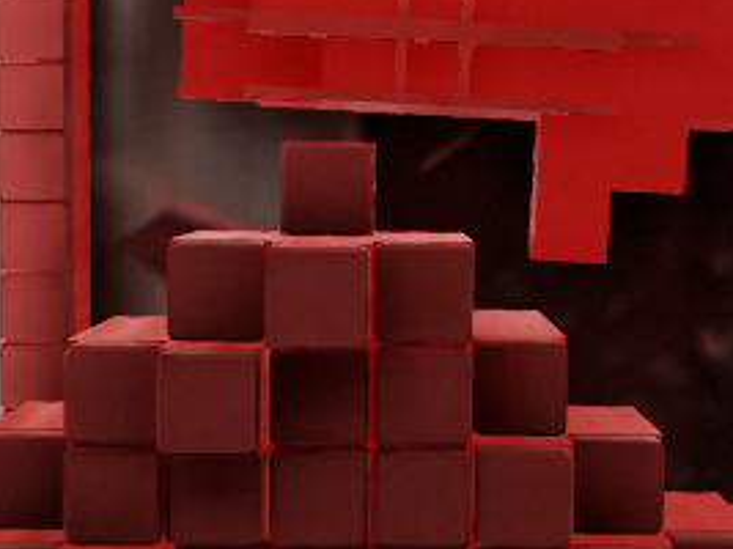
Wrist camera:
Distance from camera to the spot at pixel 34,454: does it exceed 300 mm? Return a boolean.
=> false
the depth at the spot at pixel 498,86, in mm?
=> 147
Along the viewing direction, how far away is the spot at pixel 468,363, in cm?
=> 10.6
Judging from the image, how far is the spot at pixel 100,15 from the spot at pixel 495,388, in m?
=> 0.076
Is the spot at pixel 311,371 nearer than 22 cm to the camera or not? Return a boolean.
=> true
